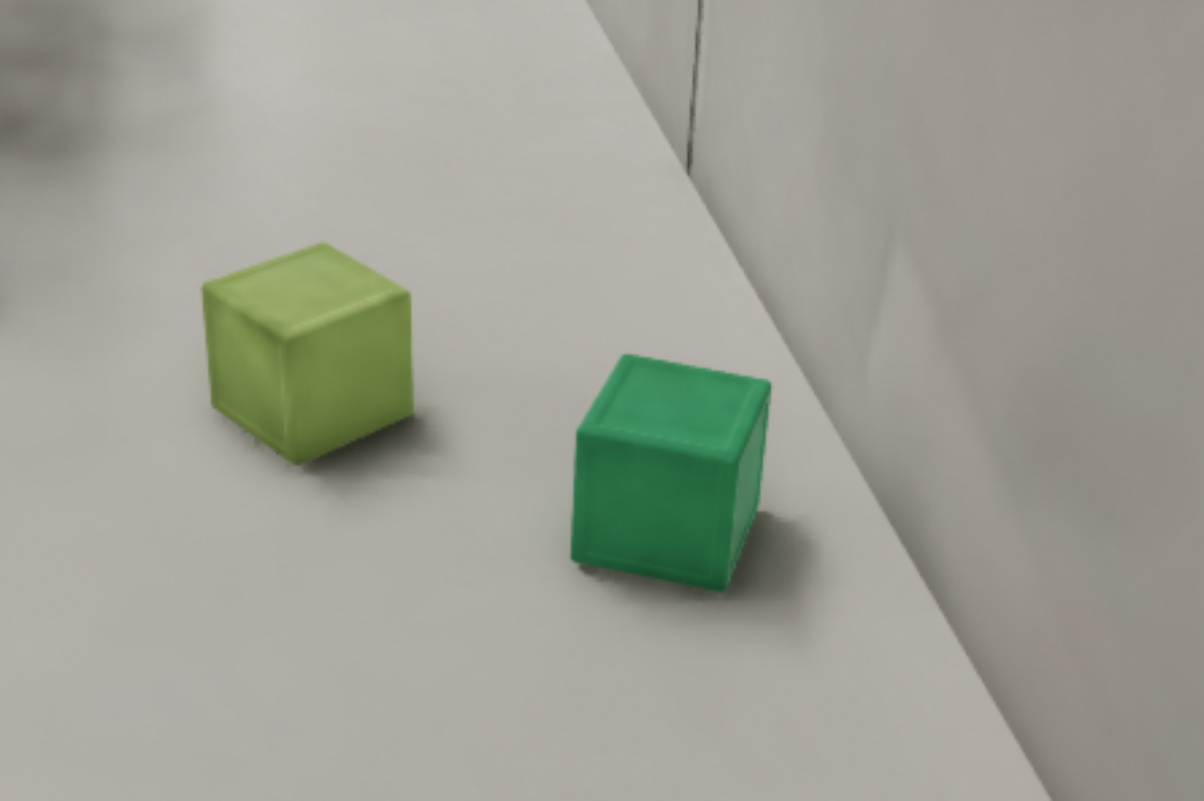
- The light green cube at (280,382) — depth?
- 59.8 cm
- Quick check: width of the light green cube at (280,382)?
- 8.0 cm
